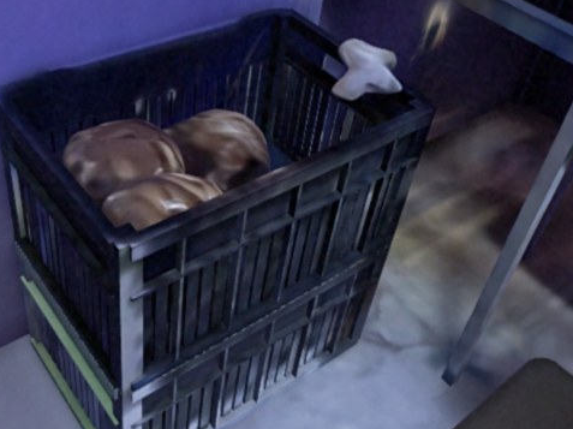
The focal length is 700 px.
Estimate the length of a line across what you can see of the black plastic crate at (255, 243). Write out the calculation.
True size ≈ 46.3 cm
Opposite edges: (150, 42), (297, 297)
Size in pixels = sqrt((297 - 150)^2 + (297 - 42)^2) = 294 px
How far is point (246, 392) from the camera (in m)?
1.226
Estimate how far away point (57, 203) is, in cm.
93.1
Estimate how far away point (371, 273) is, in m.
1.253
